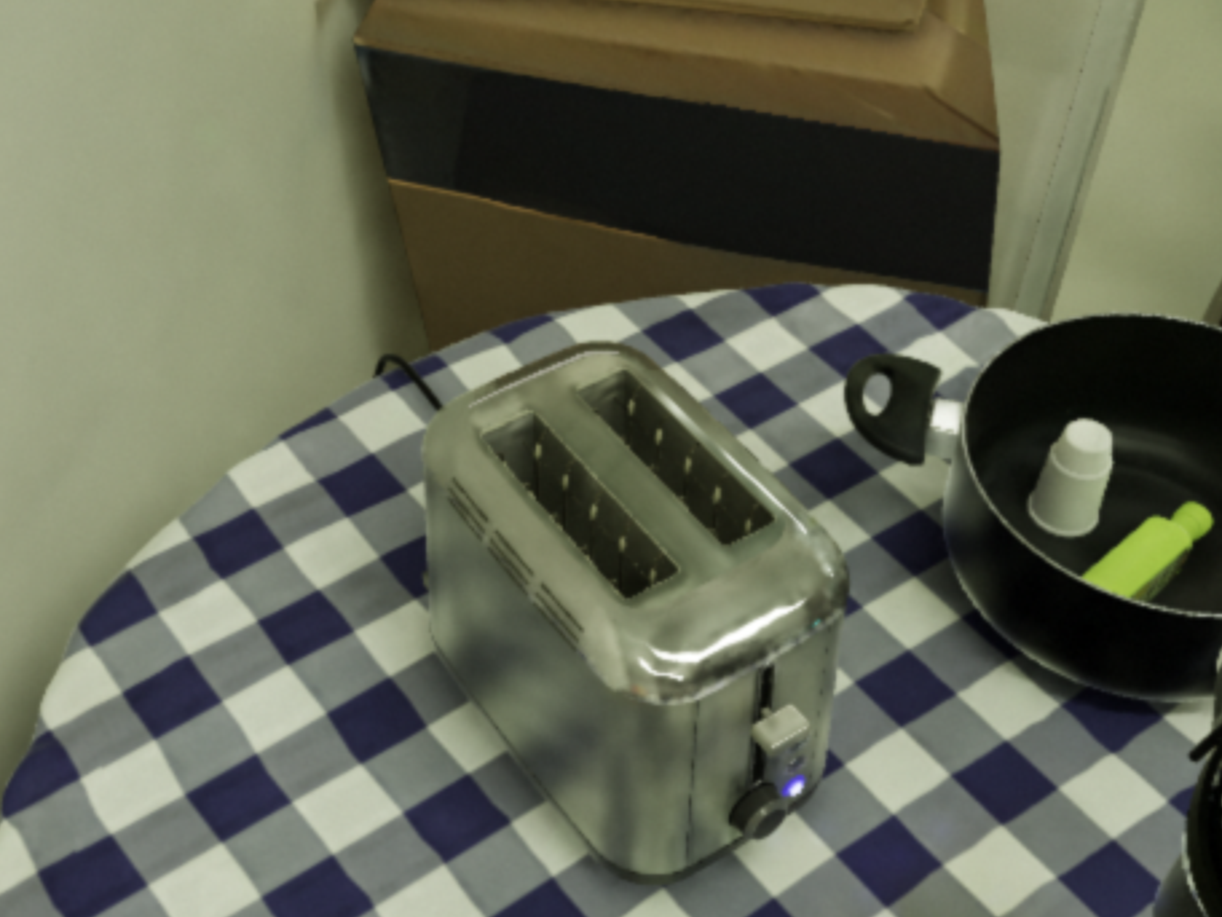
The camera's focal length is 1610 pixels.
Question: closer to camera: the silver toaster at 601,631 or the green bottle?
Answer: The silver toaster

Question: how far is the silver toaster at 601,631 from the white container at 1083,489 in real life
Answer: 15.6 inches

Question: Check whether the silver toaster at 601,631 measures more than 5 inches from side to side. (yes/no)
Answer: Yes

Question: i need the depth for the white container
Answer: 39.2 inches

